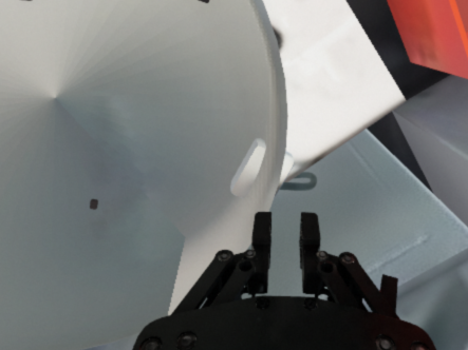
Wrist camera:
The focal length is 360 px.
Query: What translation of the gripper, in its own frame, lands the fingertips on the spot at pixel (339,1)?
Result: 1.8 inches to the right, 3.4 inches up, 7.5 inches forward
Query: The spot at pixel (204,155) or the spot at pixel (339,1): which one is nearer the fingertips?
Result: the spot at pixel (204,155)
